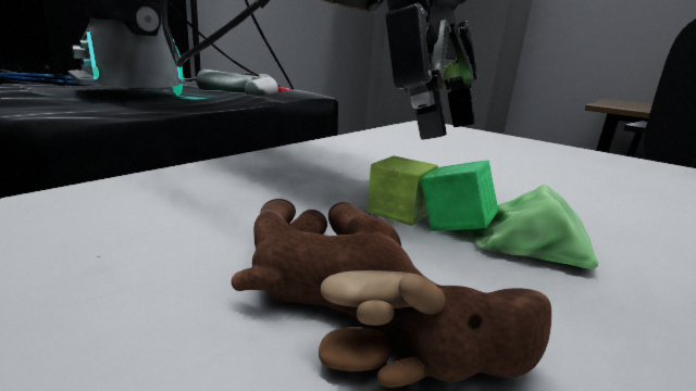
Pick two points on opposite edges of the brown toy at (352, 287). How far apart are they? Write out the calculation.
Real size ≈ 17.2 cm
Edges: (254, 242), (530, 370)
Size in the image = √((530 − 254)² + (370 − 242)²) = 304 px
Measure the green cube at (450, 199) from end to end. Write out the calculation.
Real size ≈ 6.9 cm
Edges: (426, 204), (494, 191)
Size in the image = √((494 − 426)² + (204 − 191)²) = 69 px
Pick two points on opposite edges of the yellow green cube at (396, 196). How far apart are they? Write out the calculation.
Real size ≈ 7.2 cm
Edges: (391, 220), (406, 158)
Size in the image = √((406 − 391)² + (220 − 158)²) = 64 px
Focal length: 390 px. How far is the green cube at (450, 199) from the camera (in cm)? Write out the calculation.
Depth = focal length × real size ÷ size in the image = 390 × 6.9 ÷ 69 = 39.0 cm
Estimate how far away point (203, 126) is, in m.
0.605
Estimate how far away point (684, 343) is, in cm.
25.3
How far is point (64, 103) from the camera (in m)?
0.621
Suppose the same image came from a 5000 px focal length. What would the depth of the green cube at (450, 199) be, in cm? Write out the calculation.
Depth = focal length × real size ÷ size in the image = 5000 × 6.9 ÷ 69 = 500.0 cm
